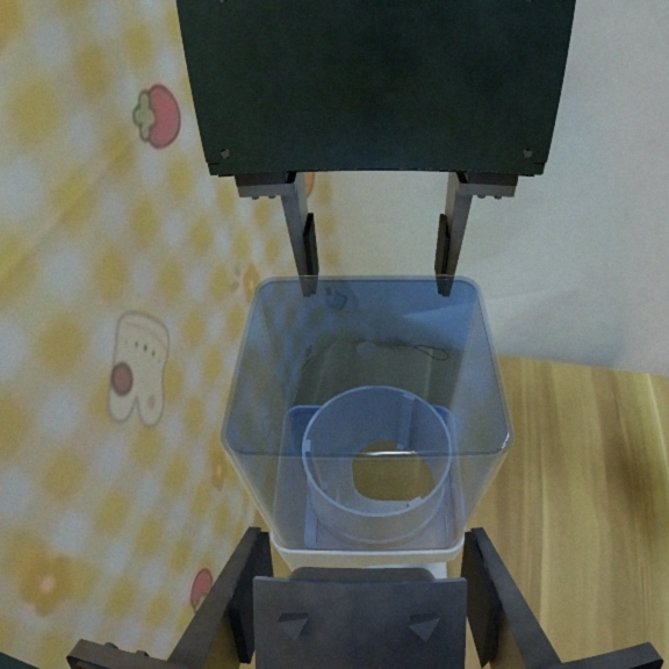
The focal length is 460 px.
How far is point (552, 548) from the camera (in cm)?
40.6
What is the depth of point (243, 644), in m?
0.10
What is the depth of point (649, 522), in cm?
41.3
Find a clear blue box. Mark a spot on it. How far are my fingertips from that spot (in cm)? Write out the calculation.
Where the fingertips would meet: at (365, 561), depth: about 14.0 cm
Clear blue box: at (323, 358), depth: about 18.1 cm
Ahead = object depth - fingertip depth = 18.1 - 14.0 = 4.1 cm
Right of the fingertips: about -1.7 cm
Down from the fingertips: about -6.7 cm
Straight-line distance = sqrt(ahead^2 + right^2 + down^2) = sqrt(4.1^2 + (-1.7)^2 + (-6.7)^2) = 8.0 cm
